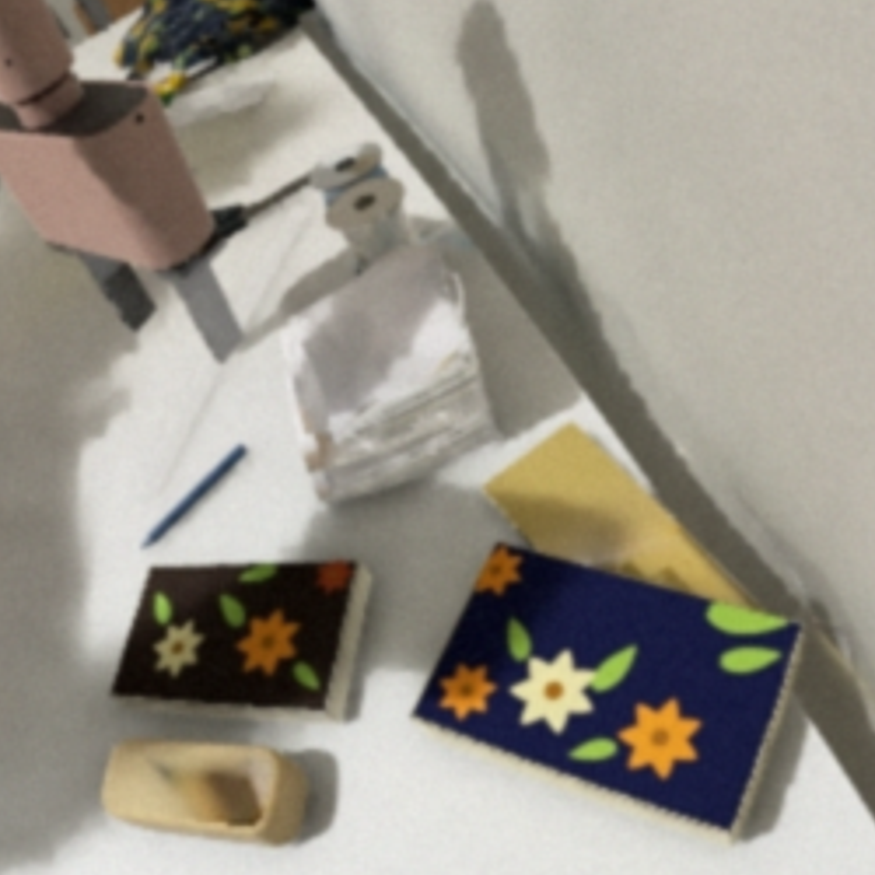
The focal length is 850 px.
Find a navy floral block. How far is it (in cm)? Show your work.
Pixel: (610, 687)
Endpoints: (570, 790), (640, 581)
Size in the image = sqrt((640 - 570)**2 + (790 - 581)**2) = 220 px
Real size ~ 10.2 cm
Distance = focal length * real size / size in the image = 850 * 10.2 / 220 = 39.4 cm
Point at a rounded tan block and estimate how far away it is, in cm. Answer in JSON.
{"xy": [166, 785], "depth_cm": 39.5}
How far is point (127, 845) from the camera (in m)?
0.42
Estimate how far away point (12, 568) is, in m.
0.57
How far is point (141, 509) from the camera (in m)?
0.56
